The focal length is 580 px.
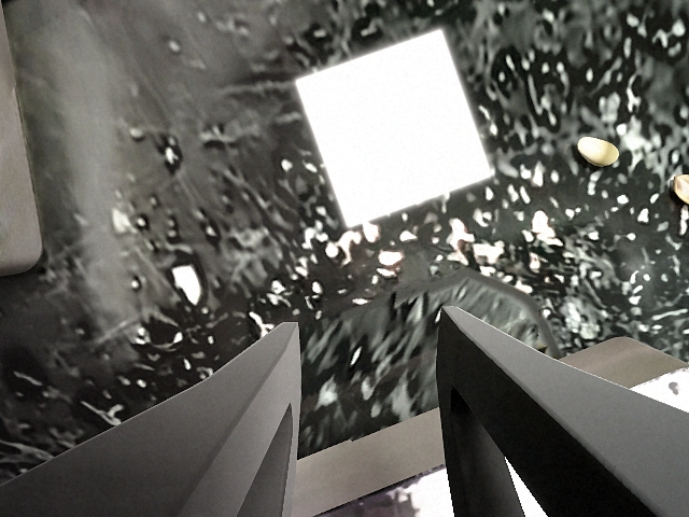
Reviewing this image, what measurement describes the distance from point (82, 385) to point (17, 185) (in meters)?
0.06

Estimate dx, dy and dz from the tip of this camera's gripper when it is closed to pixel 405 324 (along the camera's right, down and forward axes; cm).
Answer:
(1.4, 0.5, 7.5)

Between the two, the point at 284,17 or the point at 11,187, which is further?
the point at 284,17

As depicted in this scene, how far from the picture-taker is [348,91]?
17.4 cm

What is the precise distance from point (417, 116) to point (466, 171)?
0.02 m

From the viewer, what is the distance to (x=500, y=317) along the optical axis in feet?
0.58

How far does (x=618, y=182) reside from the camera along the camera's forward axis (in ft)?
0.58

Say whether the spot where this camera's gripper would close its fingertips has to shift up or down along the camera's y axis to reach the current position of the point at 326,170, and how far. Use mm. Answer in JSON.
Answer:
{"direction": "up", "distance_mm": 42}

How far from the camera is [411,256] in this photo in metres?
0.18

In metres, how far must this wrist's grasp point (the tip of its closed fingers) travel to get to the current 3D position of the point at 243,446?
0.05

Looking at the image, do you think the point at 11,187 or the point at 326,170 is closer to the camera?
the point at 11,187

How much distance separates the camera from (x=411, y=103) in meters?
0.17

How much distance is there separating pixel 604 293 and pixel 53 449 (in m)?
0.17

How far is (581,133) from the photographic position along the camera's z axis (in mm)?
177

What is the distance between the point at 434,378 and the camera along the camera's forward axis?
0.18 meters

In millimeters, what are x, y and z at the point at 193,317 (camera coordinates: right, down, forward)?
(-46, 18, 175)

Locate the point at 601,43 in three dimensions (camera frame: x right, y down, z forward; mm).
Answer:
(79, -66, 176)

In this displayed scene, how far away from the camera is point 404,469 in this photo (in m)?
0.13

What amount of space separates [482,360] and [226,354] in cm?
12.0

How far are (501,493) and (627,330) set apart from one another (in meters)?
0.12

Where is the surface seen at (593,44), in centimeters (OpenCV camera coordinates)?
(7.7, -6.6, 17.6)

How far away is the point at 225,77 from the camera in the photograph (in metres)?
0.17

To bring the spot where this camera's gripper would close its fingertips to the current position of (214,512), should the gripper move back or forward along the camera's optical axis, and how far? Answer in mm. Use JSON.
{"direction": "back", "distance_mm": 54}

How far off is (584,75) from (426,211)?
0.06 m

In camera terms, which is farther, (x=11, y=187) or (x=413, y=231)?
(x=413, y=231)
